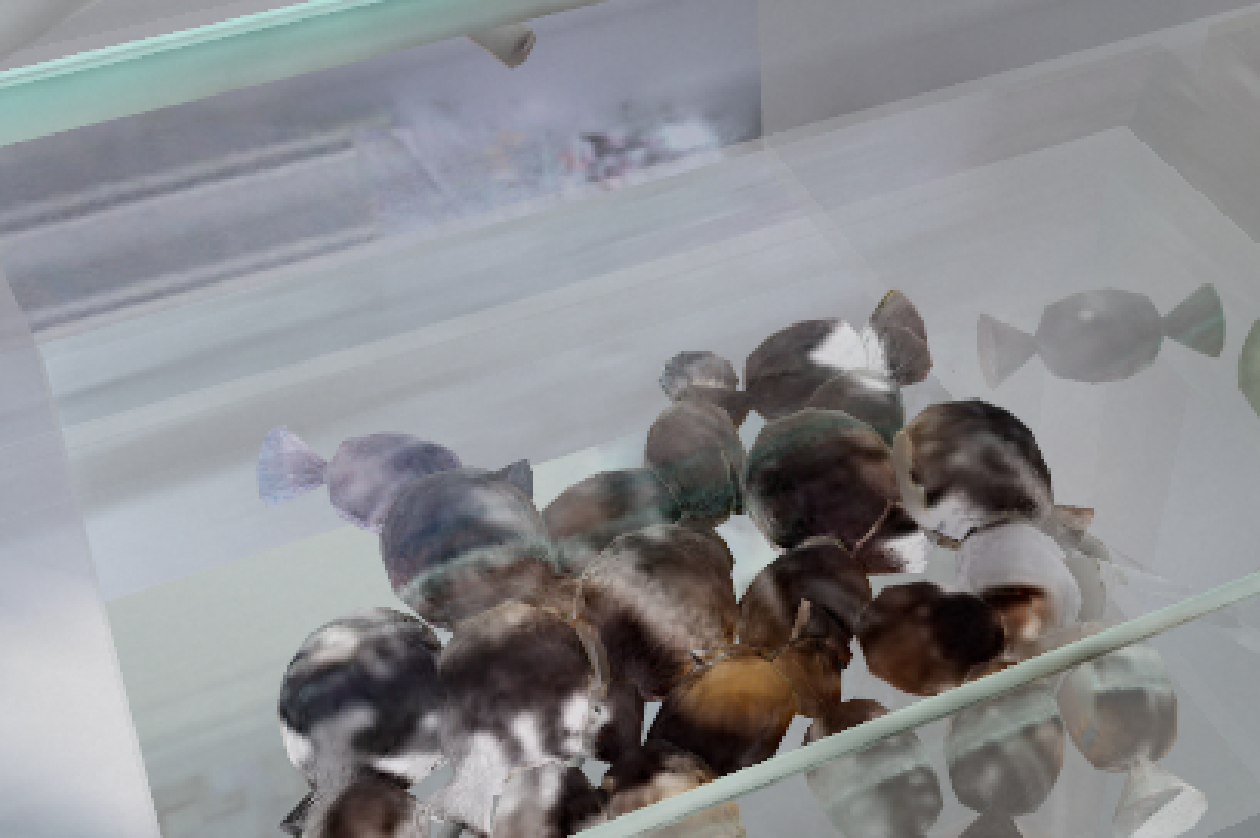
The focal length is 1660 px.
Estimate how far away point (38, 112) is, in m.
0.094
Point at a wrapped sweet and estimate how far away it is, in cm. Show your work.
Position in the image: (1184, 808)
Endpoints: (1134, 824), (1204, 800)
Span in pixels = √((1204 - 1134)² + (824 - 800)²) = 74 px
Actual span ≈ 1.0 cm
Distance from the camera = focal length · actual span / span in pixels = 1660 · 1.0 / 74 = 22.4 cm
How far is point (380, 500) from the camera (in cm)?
26.4
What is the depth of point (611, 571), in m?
0.239
